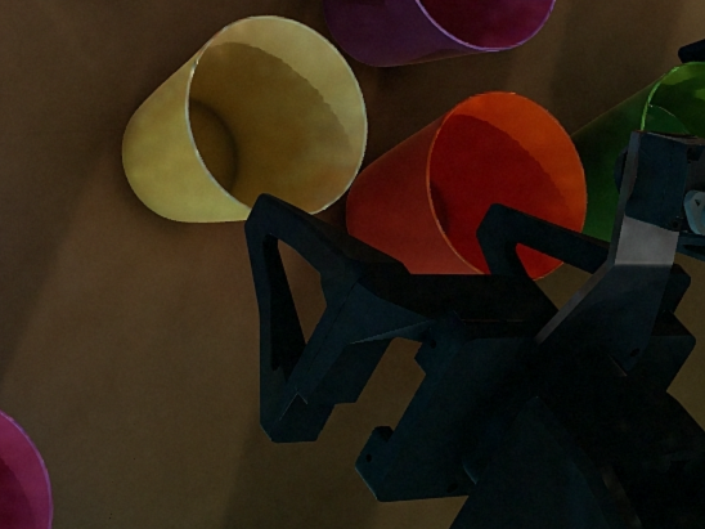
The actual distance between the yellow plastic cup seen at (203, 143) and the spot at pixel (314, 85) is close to 6 cm.
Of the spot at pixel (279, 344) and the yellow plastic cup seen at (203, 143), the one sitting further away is the yellow plastic cup seen at (203, 143).
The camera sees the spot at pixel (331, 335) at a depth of 60 cm.
